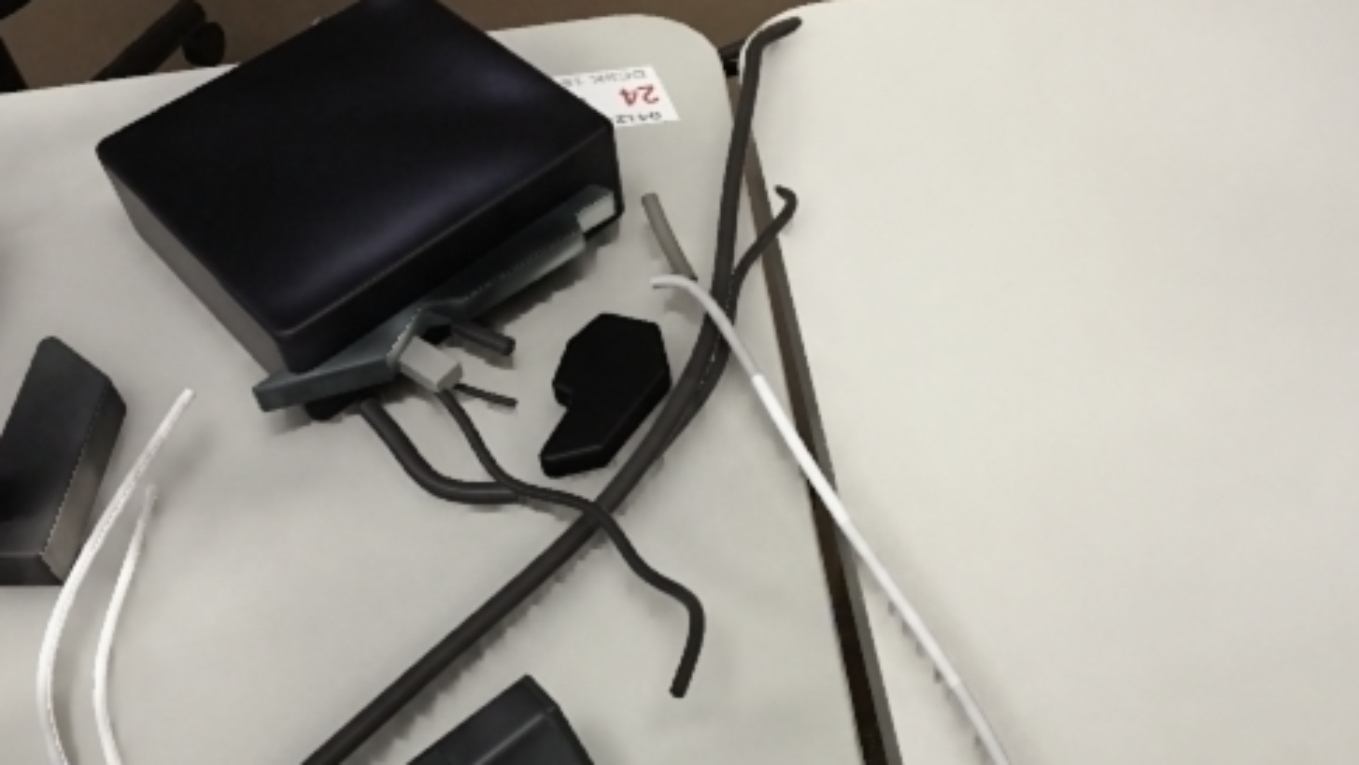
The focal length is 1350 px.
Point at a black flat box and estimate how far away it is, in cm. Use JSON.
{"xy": [472, 155], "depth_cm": 37.7}
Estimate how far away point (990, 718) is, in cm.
29.7
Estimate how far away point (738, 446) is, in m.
0.35
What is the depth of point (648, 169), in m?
0.42
